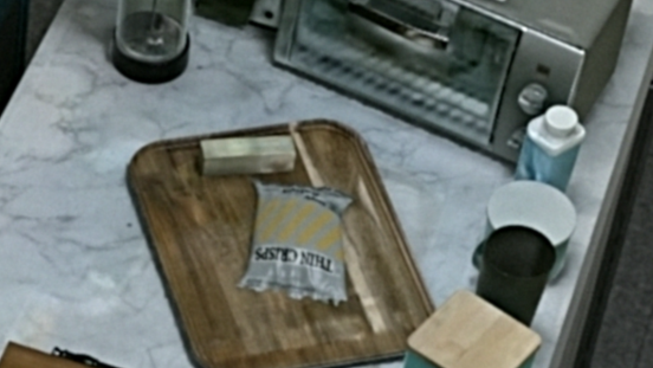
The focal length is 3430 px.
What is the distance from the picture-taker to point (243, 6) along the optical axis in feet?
14.80

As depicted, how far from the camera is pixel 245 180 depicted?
434.3 centimetres

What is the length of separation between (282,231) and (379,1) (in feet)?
1.09

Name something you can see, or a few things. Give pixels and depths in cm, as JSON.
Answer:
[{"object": "silver toaster oven", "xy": [419, 36], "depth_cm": 432.7}, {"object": "brown wooden tray", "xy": [252, 333], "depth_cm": 416.9}]

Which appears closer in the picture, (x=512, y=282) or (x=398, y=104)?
(x=512, y=282)

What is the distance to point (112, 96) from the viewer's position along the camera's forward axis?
4.43 m

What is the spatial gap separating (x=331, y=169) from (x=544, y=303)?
0.33 m

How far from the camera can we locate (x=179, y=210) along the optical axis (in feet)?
14.09

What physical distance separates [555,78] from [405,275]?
31.3 cm

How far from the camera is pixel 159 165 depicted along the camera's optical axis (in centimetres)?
434.3

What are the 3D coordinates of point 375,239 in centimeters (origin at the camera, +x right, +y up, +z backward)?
(6.2, -7.0, -430.0)

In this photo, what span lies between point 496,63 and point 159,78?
446mm

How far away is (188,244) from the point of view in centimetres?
425.6

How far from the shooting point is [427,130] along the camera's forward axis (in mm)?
4458

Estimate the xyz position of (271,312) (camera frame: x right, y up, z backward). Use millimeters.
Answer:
(-67, -158, -4195)

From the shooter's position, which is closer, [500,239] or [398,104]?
[500,239]

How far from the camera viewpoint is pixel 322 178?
171.73 inches
